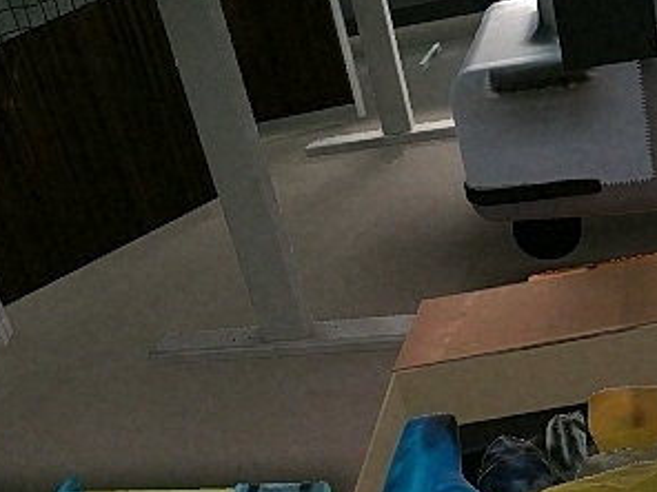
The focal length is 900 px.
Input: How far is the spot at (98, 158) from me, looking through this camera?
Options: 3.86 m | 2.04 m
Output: 2.04 m
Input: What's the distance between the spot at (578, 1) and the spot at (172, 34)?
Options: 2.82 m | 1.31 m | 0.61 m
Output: 0.61 m
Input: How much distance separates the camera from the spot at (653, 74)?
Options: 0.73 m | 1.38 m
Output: 1.38 m
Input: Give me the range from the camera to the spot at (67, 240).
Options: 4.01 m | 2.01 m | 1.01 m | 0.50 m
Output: 2.01 m
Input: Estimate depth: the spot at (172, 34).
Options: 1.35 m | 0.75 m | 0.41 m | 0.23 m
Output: 1.35 m
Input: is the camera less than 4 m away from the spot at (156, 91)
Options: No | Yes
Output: Yes
